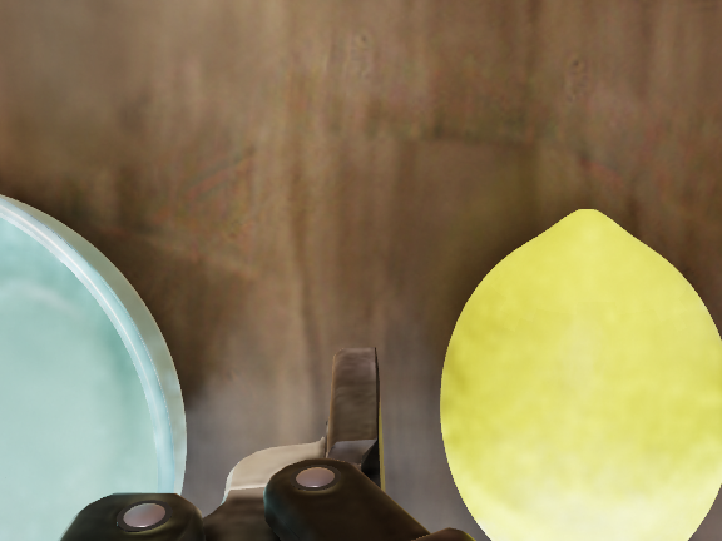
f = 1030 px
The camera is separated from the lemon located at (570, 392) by 14.4 cm.
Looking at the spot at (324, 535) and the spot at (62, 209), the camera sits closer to the spot at (324, 535).
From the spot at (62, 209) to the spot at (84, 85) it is 2.2 cm.
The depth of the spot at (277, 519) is 11.2 cm.
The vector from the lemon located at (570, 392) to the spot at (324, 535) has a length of 5.2 cm.
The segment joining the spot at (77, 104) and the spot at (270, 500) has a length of 9.1 cm.
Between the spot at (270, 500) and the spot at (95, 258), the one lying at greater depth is the spot at (95, 258).
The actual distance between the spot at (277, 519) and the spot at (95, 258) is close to 5.9 cm.
